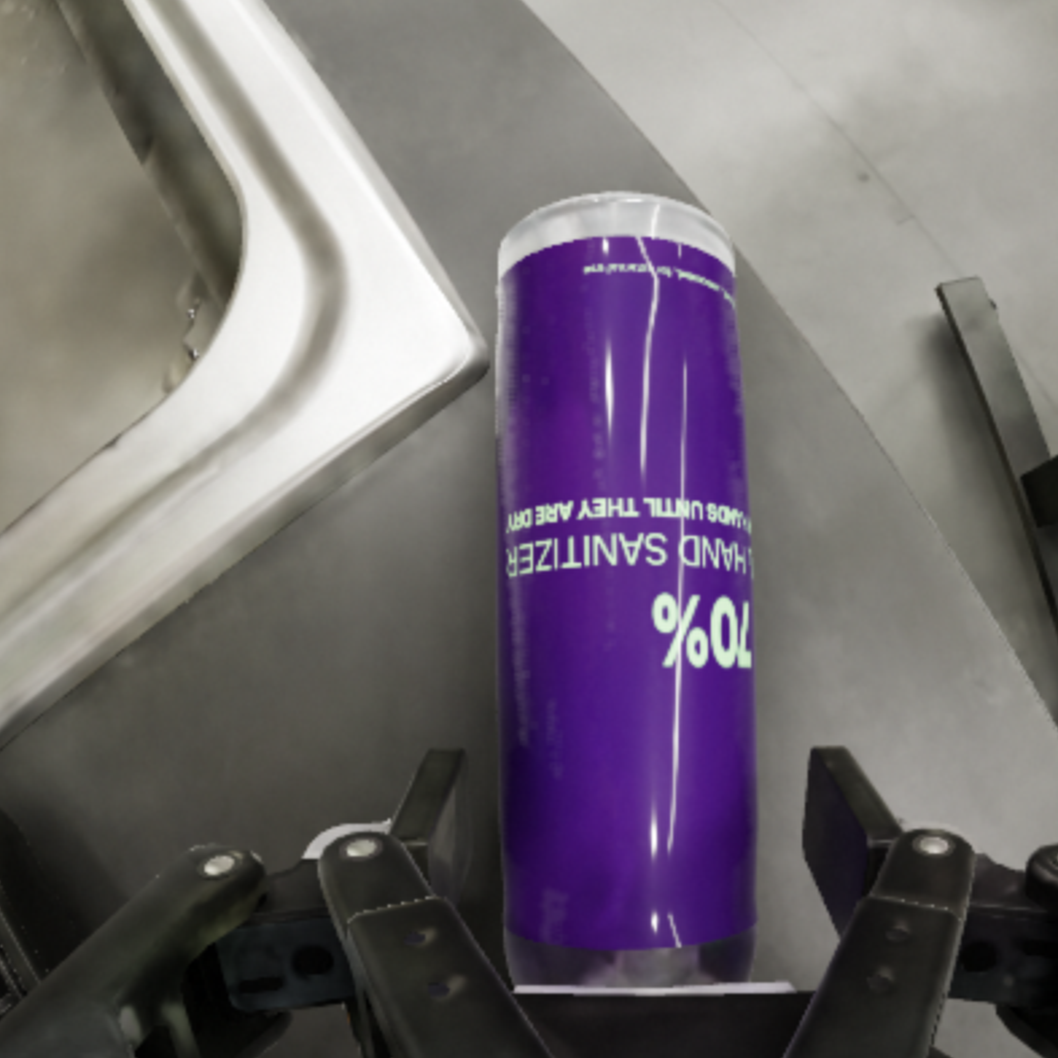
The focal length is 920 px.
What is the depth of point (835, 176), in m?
1.088
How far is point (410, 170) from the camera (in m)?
0.197
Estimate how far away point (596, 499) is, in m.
0.147
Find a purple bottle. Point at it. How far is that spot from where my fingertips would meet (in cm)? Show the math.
Where the fingertips would meet: at (637, 783), depth: about 16.7 cm
Purple bottle: at (660, 787), depth: about 14.5 cm
Forward = object depth - fingertip depth = 14.5 - 16.7 = -2.2 cm
Right of the fingertips: about 0.3 cm
Down from the fingertips: about -0.2 cm
Distance = sqrt(forward^2 + right^2 + down^2) = sqrt((-2.2)^2 + 0.3^2 + (-0.2)^2) = 2.2 cm
